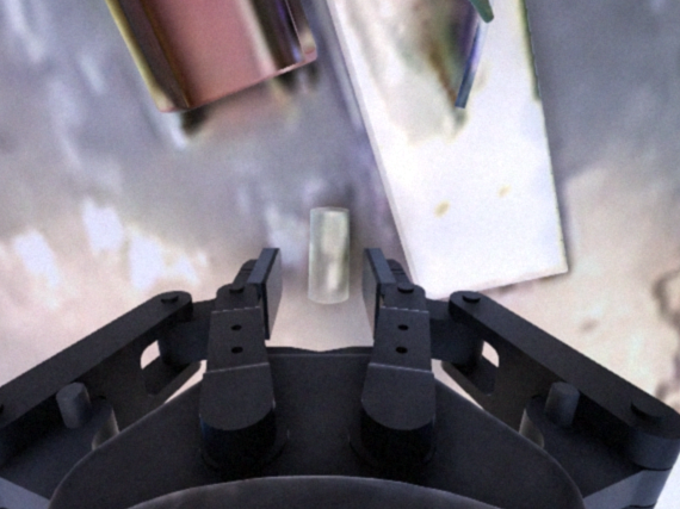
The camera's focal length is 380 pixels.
[INFO] the spot at pixel (25, 506)/the spot at pixel (311, 286) closer to camera: The spot at pixel (25, 506)
[INFO] distance camera to the spot at pixel (168, 87): 0.130 metres
[INFO] straight-line distance the spot at pixel (168, 87) to the spot at pixel (408, 255): 0.109 metres
[INFO] the spot at pixel (365, 278) ↔ the spot at pixel (311, 286) distance: 0.025 metres
